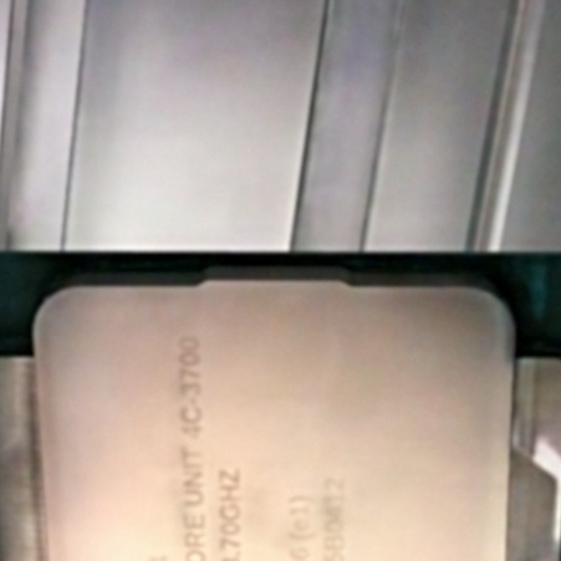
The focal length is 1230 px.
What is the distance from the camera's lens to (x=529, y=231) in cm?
16.2

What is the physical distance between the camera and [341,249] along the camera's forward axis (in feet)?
0.568

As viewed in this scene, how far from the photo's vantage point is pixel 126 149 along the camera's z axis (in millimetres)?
162

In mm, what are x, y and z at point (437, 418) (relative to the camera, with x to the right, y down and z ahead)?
(13, 11, 101)

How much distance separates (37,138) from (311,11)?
1.72 inches

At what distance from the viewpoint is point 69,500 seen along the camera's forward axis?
0.344ft

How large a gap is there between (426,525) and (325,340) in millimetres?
19

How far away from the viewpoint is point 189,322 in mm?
99

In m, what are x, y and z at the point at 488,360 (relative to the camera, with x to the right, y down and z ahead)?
(0.017, 0.006, 0.099)

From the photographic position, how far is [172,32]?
0.516 feet

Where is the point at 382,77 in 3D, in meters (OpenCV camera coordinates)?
(0.014, -0.028, 0.165)

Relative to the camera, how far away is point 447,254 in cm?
10.0

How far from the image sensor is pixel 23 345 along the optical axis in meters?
0.104

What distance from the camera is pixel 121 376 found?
0.101m
